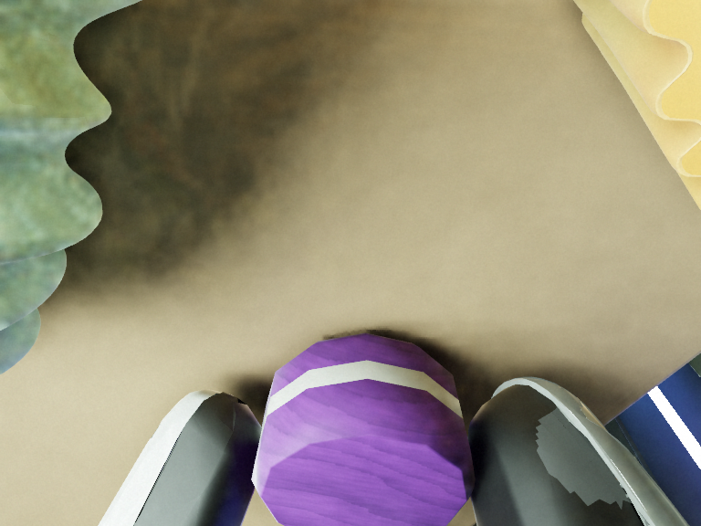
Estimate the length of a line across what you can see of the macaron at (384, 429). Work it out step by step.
Real size ≈ 3.4 cm
Endpoints: (262, 429), (465, 429)
Size in pixels = 465 - 262 = 203 px
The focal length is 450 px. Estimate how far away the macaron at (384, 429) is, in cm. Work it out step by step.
Depth = focal length * real size / size in pixels = 450 * 3.4 / 203 = 7.5 cm
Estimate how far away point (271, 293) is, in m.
0.080
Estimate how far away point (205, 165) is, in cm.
6.7
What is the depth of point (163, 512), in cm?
7.4
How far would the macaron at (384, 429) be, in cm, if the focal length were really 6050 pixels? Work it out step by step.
Depth = focal length * real size / size in pixels = 6050 * 3.4 / 203 = 101.3 cm
